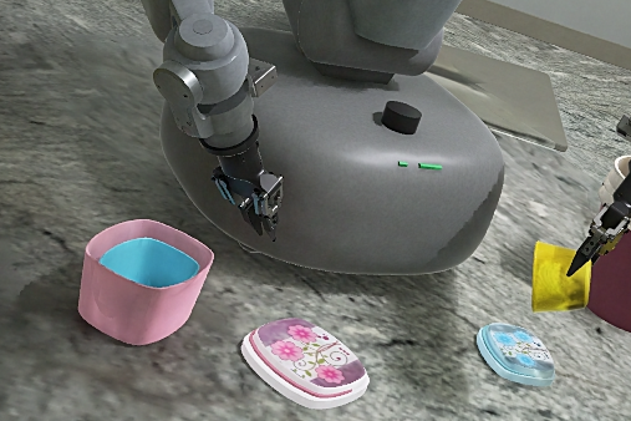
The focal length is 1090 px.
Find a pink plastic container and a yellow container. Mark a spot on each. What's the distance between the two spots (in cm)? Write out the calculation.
Pink plastic container: pixel (122, 304), depth ≈ 141.2 cm
Yellow container: pixel (546, 260), depth ≈ 149.3 cm
Difference in the image plane ≈ 56.4 cm
Depth difference = 149.3 − 141.2 = 8.1 cm
Distance = √(difference in the image plane² + depth difference²) = √(56.4² + 8.1²) = 57.0 cm
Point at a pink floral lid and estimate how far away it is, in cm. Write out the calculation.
Pixel: (317, 355)
Opposite edges: (255, 330), (357, 398)
Size in the image = √((357 − 255)² + (398 − 330)²) = 123 px
True size ≈ 17.2 cm
Distance from the camera = focal length × true size / size in the image = 1090 × 17.2 / 123 = 152.4 cm
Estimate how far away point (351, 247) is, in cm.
167.9
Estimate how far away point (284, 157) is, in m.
1.618
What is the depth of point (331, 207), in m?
1.637
